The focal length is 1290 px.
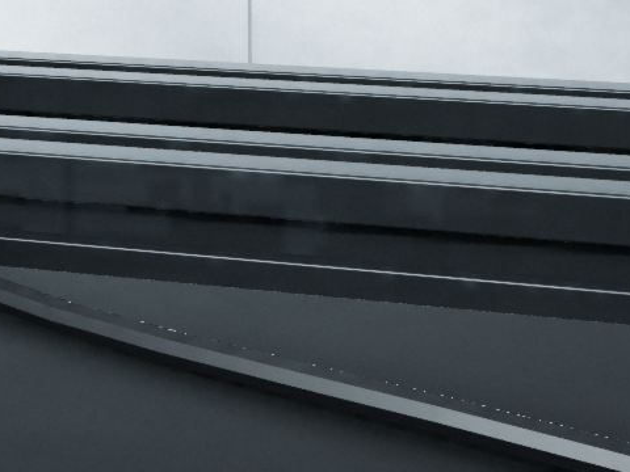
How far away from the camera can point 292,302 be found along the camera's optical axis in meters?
0.259

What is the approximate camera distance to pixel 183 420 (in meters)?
0.211

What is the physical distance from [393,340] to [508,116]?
9.9 cm

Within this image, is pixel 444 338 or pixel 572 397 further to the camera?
pixel 444 338

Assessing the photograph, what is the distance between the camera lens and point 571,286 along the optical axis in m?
0.257

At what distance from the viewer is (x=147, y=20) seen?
69.3 cm

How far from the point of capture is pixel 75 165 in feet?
0.891

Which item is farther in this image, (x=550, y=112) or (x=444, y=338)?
(x=550, y=112)

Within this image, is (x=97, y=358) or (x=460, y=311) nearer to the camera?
(x=97, y=358)

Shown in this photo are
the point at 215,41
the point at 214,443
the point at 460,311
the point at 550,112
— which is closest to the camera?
the point at 214,443

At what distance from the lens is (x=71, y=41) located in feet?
2.313

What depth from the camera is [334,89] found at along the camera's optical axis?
0.331 metres

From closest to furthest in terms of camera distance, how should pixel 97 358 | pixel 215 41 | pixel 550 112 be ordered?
pixel 97 358 < pixel 550 112 < pixel 215 41

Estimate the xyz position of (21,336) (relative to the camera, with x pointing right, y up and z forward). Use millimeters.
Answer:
(-55, -19, 242)

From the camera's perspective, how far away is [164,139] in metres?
0.286

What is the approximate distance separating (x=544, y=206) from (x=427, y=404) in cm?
6.5

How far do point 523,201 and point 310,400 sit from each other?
6.7 cm

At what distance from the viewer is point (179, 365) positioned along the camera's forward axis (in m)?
0.226

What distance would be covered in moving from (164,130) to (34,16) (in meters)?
0.440

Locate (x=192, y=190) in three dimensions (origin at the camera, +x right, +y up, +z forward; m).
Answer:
(-0.025, 0.009, 0.267)

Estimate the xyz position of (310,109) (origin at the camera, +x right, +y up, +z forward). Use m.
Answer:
(-0.001, 0.032, 0.332)

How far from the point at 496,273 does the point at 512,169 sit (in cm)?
2.3

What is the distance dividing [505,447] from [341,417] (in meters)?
0.029
